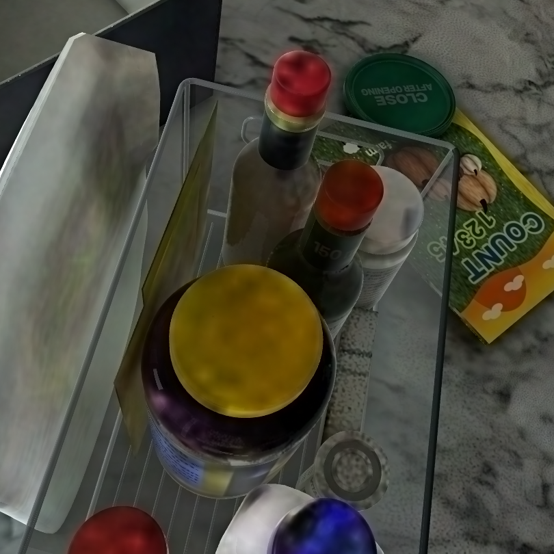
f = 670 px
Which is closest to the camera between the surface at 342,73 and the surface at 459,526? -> the surface at 459,526
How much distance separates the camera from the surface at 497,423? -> approximately 42.0 centimetres
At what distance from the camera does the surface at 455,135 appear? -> approximately 50.2 centimetres
